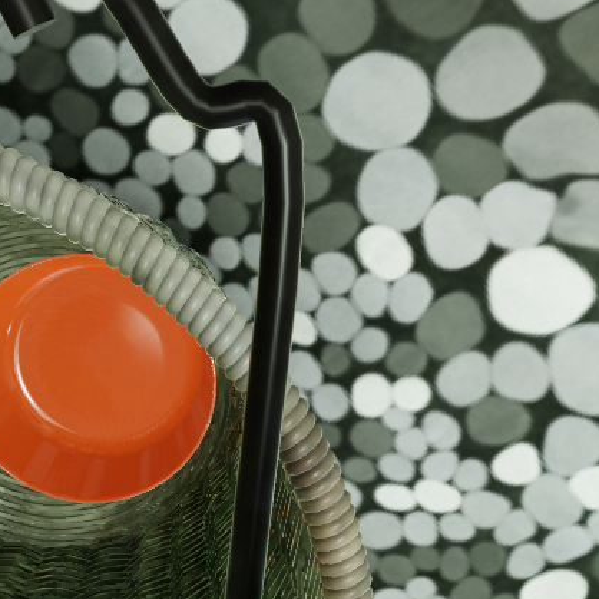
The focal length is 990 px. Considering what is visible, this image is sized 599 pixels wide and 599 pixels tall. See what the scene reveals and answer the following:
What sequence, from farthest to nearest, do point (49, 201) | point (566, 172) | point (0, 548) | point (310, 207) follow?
point (0, 548)
point (310, 207)
point (566, 172)
point (49, 201)

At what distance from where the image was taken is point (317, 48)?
453mm

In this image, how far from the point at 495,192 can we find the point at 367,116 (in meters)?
0.068

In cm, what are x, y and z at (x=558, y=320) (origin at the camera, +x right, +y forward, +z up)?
(12.1, 46.6, -1.0)

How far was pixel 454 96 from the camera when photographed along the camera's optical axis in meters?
0.450

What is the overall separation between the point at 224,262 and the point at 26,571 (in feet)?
0.613

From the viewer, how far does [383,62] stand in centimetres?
45.1

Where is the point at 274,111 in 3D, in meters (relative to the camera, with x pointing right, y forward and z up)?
(-0.003, 0.126, 0.024)

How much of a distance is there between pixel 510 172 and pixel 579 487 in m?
0.165

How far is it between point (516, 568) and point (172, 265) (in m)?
0.355

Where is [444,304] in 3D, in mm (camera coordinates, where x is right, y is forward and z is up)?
(69, 474, -2)

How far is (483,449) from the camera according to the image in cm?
49.3

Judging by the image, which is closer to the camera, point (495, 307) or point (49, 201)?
point (49, 201)

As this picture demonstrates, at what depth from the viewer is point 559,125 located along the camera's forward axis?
1.459ft

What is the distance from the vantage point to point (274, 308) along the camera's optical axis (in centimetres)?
13.2

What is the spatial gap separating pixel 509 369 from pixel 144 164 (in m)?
0.203

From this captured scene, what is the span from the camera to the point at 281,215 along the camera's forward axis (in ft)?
0.423

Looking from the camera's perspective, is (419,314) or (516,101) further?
(419,314)

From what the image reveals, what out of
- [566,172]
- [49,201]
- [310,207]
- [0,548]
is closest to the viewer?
[49,201]

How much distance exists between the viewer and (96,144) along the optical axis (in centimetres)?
48.7

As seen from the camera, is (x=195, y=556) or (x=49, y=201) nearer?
(x=49, y=201)

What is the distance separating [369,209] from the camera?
471 millimetres

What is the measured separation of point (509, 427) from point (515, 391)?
0.020 metres
